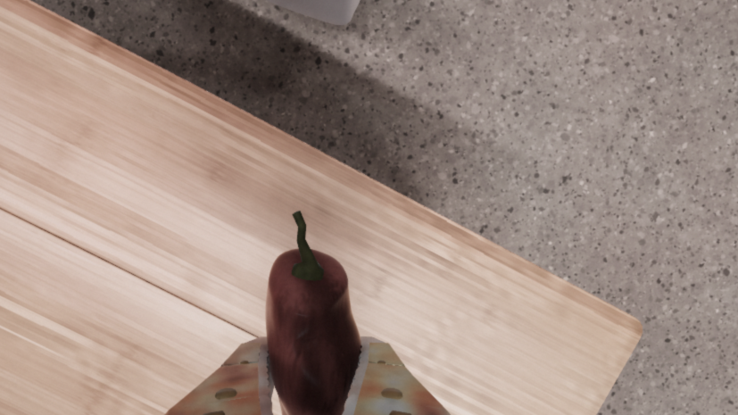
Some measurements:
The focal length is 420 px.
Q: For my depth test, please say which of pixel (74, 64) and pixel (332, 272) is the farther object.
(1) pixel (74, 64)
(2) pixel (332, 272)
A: (1) pixel (74, 64)
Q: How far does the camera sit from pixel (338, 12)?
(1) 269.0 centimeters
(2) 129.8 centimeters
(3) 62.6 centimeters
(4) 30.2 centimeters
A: (3) 62.6 centimeters
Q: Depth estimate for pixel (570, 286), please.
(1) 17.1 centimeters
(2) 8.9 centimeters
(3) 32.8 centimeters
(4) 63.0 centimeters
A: (3) 32.8 centimeters
